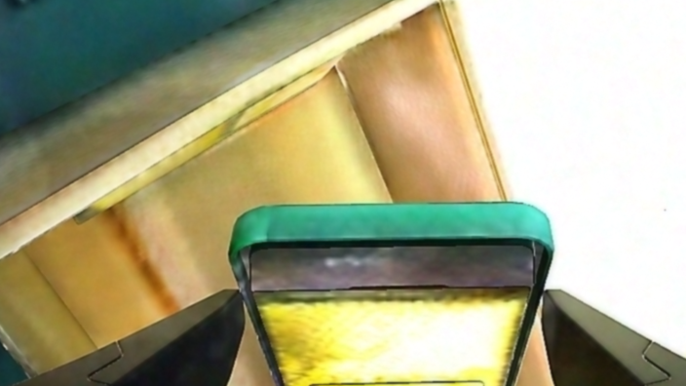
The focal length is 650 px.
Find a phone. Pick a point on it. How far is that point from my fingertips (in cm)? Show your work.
Where the fingertips would meet: at (401, 302), depth ≈ 15.3 cm
Phone: at (382, 343), depth ≈ 16.5 cm
Forward = object depth − fingertip depth = 16.5 − 15.3 = 1.2 cm
Right of the fingertips ≈ -0.5 cm
Down from the fingertips ≈ 1.4 cm
Distance = √(forward² + right² + down²) = √(1.2² + (-0.5)² + 1.4²) = 1.9 cm
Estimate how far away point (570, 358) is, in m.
0.129
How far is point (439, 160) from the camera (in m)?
0.217
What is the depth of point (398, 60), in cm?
20.4
